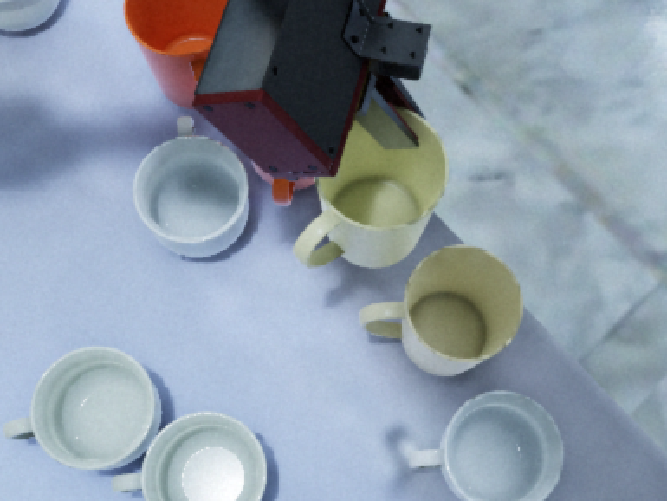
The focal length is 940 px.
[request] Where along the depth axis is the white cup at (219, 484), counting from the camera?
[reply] 0.696 meters
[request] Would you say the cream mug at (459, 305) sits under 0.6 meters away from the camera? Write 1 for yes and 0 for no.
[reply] 0
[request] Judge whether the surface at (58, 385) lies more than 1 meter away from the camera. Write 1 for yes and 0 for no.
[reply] 0
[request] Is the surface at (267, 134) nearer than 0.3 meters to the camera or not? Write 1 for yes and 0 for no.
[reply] 0
